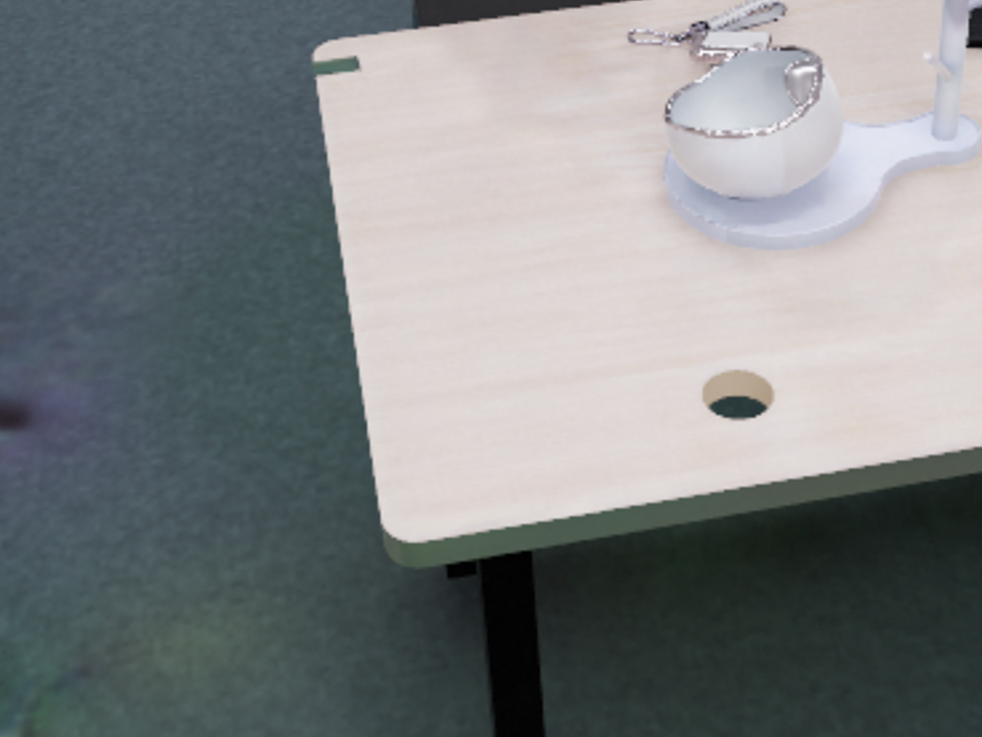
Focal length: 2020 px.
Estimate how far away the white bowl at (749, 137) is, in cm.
148.9
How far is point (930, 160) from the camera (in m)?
1.575
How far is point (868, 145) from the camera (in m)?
1.584
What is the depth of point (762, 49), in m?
1.553
